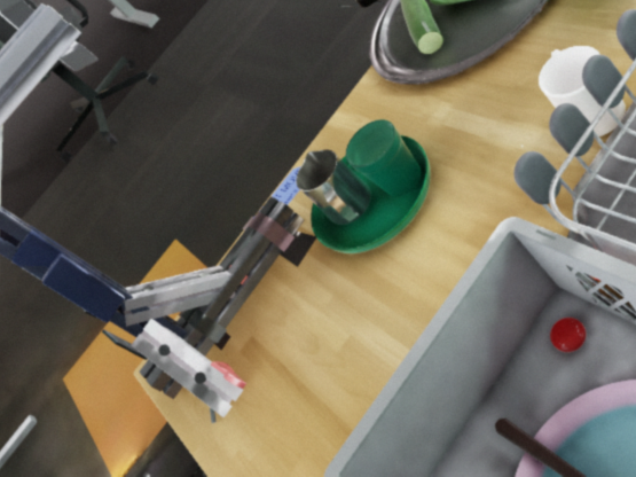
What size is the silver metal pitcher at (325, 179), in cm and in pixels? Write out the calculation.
Real size ≈ 10.9 cm
Edges: (304, 158), (361, 215)
Size in the image = √((361 - 304)² + (215 - 158)²) = 81 px
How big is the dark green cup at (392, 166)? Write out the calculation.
Real size ≈ 10.5 cm
Edges: (357, 130), (414, 188)
Size in the image = √((414 - 357)² + (188 - 130)²) = 81 px
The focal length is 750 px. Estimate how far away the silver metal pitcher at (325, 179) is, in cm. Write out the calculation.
Depth = focal length × real size / size in the image = 750 × 10.9 / 81 = 100.9 cm
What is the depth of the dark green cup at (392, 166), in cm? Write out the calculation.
Depth = focal length × real size / size in the image = 750 × 10.5 / 81 = 97.2 cm
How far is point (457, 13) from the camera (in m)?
1.159
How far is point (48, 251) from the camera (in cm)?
88.2
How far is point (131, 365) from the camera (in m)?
2.413
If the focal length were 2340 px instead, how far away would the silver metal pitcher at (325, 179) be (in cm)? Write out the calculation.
Depth = focal length × real size / size in the image = 2340 × 10.9 / 81 = 314.9 cm
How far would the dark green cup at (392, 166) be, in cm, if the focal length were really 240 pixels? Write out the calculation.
Depth = focal length × real size / size in the image = 240 × 10.5 / 81 = 31.1 cm
